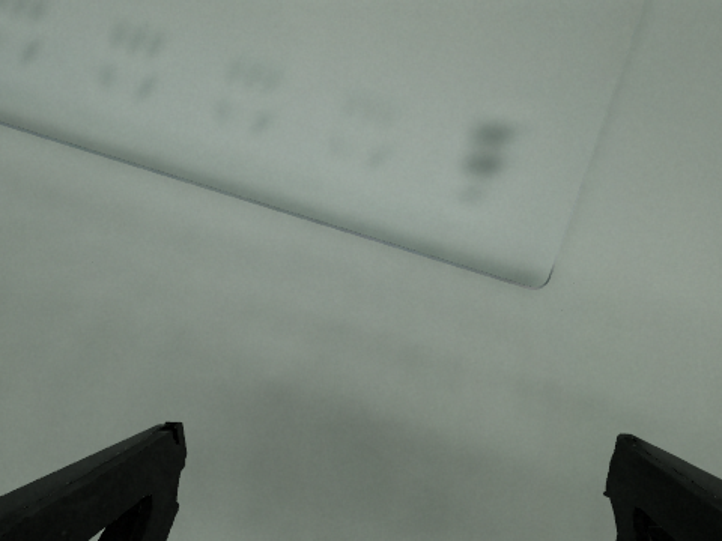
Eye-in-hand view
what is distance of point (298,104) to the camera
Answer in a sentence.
Point (298,104) sits about 15.6 centimeters away.
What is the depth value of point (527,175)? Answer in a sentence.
I'd say 15.2 centimeters.
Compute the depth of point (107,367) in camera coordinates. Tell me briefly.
Maybe 17.2 centimeters.
